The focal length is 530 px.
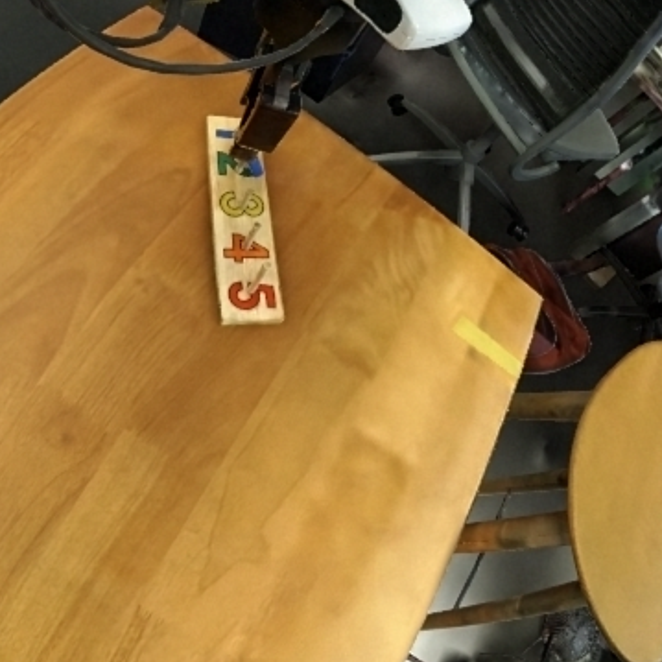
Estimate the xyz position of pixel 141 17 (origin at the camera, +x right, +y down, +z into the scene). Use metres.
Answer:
(-0.224, -0.358, 0.506)

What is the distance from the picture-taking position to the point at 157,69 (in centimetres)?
18.0

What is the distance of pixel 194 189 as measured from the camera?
1.525 feet

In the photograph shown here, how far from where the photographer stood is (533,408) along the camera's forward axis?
723 millimetres

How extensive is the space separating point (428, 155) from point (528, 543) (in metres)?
1.256

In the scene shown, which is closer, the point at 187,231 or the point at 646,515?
the point at 187,231

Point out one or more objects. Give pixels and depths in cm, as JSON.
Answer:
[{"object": "wooden peg board", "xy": [242, 201], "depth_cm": 45.2}, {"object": "stool", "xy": [642, 460], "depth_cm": 55.5}]

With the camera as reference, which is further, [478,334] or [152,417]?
[478,334]

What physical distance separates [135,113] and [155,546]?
15.51 inches

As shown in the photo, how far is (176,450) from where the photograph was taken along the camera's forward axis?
1.267 feet

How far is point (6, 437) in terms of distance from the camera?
1.101 feet

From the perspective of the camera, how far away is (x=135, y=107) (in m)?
0.467

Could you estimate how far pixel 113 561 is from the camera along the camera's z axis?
1.113ft

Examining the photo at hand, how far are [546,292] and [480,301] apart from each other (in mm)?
1147

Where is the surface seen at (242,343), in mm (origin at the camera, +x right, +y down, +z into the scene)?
(-74, 11, 436)

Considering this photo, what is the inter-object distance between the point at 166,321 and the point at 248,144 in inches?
6.25

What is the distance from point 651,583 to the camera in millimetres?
491

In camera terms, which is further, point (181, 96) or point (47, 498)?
point (181, 96)
